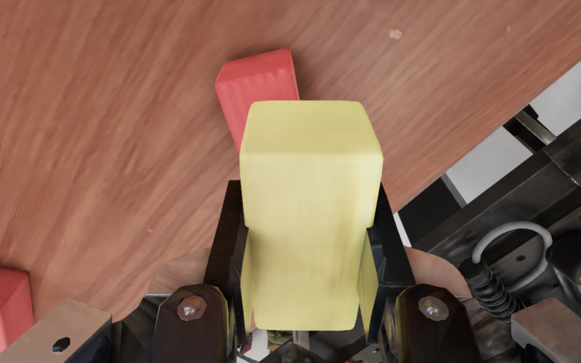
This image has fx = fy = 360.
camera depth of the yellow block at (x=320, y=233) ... 8 cm
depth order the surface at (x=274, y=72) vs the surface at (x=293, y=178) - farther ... the surface at (x=274, y=72)
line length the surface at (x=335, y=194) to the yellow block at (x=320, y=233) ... 1 cm
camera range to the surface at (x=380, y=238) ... 8 cm
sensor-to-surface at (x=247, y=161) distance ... 7 cm
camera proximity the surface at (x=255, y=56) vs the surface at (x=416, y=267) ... the surface at (x=416, y=267)
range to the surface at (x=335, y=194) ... 8 cm
